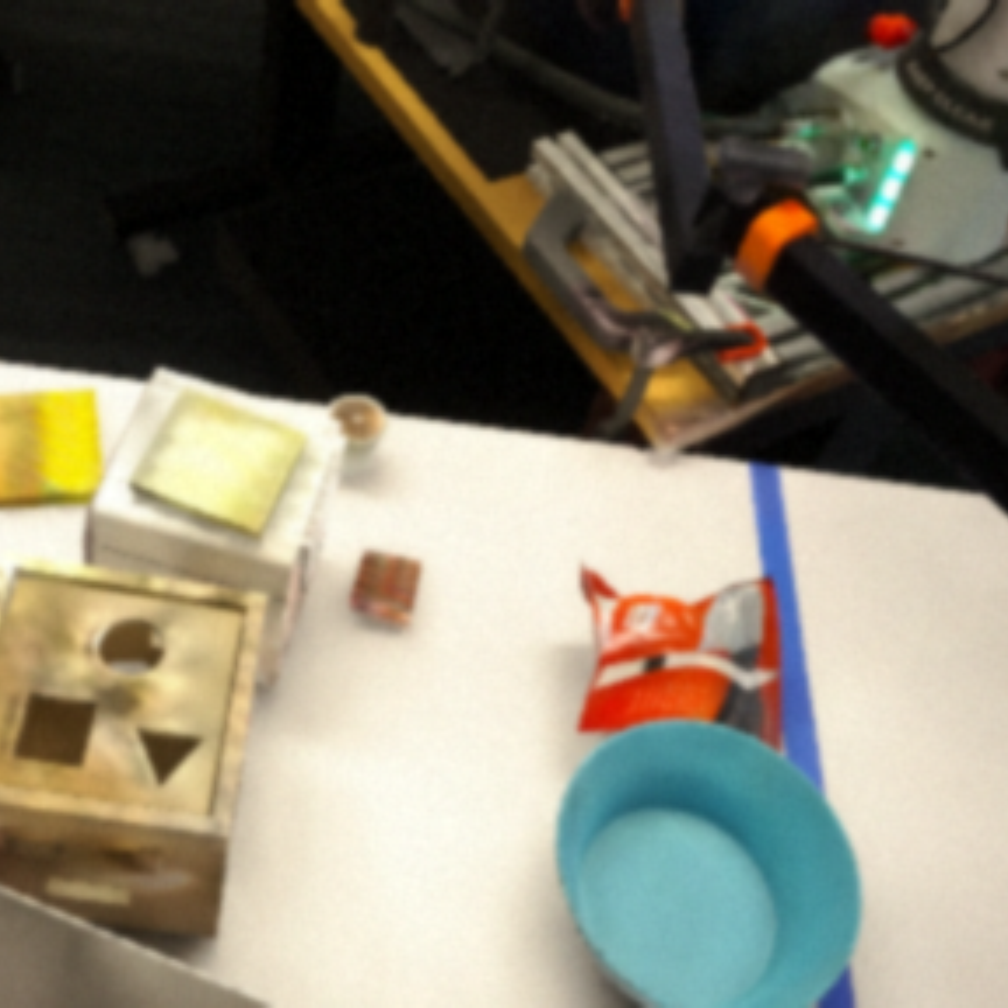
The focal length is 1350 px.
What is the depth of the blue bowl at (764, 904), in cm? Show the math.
Real size ≈ 17.3 cm
Edge pixels: (556, 862), (856, 862)
Size in pixels = 856 - 556 = 300 px
Depth = focal length × real size / size in pixels = 1350 × 17.3 / 300 = 77.8 cm
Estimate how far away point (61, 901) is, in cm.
73.0
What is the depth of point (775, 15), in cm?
108.5
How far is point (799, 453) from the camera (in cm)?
125.2
